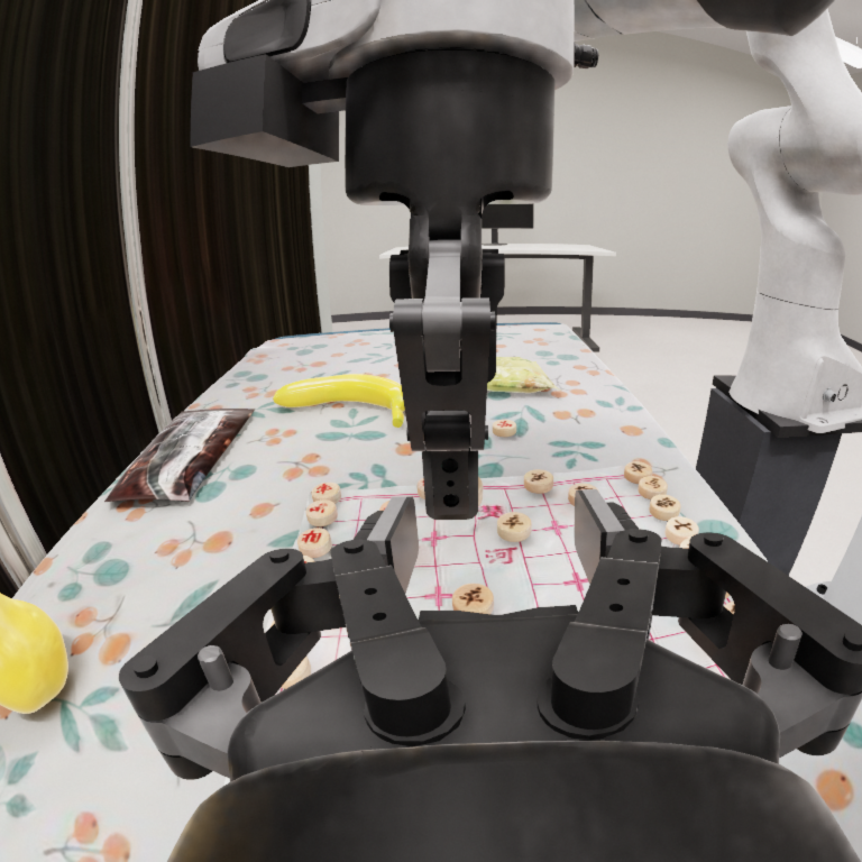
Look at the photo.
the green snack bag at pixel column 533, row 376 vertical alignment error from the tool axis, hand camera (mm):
up 6
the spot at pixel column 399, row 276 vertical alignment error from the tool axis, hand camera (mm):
up 82
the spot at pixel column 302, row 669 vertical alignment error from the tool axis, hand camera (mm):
down 103
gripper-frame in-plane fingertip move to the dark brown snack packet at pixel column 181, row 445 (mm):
left 325, down 39
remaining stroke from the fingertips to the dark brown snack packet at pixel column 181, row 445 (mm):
261
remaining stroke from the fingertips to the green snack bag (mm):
429
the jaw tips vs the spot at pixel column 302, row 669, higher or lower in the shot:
higher
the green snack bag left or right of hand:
right
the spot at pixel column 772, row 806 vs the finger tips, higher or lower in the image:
lower
